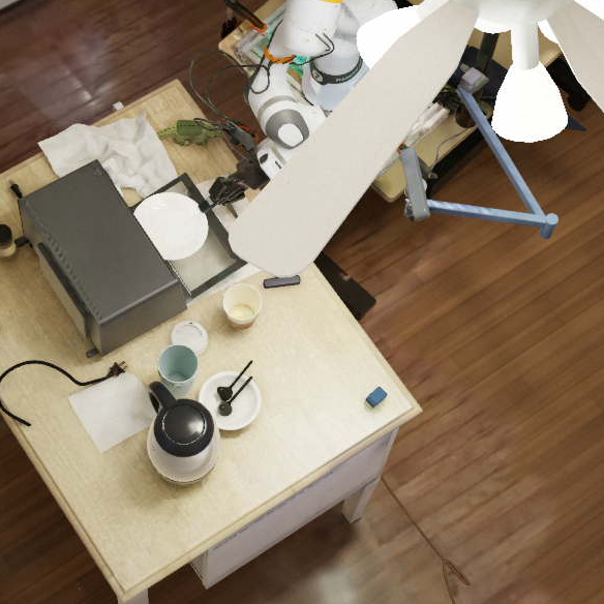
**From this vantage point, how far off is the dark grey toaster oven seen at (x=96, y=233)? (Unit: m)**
3.43 metres.

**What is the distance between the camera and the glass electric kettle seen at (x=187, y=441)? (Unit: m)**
3.24 metres.

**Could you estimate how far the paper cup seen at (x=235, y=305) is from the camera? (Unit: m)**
3.59 metres.

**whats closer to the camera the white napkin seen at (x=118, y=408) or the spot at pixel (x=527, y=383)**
The white napkin seen at (x=118, y=408).

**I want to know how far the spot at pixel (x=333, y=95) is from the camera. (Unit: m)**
3.79 metres.

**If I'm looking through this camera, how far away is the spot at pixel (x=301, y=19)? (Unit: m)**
3.20 metres.

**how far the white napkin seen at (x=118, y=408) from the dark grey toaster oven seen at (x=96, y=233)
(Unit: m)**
0.40 metres.

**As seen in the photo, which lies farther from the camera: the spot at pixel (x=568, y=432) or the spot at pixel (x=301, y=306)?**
The spot at pixel (x=568, y=432).

